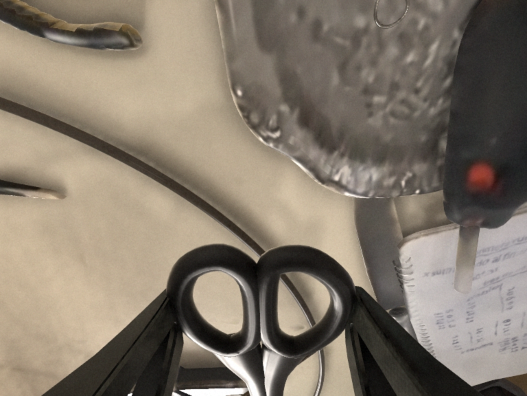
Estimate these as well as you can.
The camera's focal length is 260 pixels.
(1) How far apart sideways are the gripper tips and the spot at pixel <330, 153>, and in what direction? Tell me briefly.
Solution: For the spot at pixel <330, 153>: 3.4 cm right.
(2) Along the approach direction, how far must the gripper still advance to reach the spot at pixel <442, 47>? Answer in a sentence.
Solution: The spot at pixel <442, 47> is 7.0 cm ahead.
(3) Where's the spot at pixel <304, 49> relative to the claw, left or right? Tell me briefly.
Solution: My answer: right.
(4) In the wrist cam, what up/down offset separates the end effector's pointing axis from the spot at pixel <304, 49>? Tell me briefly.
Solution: 8.1 cm up relative to the gripper axis.
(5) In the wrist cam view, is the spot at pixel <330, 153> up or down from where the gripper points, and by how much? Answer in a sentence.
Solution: It's 3.5 cm up.
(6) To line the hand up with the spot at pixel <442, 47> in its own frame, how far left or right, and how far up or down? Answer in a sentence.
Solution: It's 8.1 cm right and 8.2 cm up.
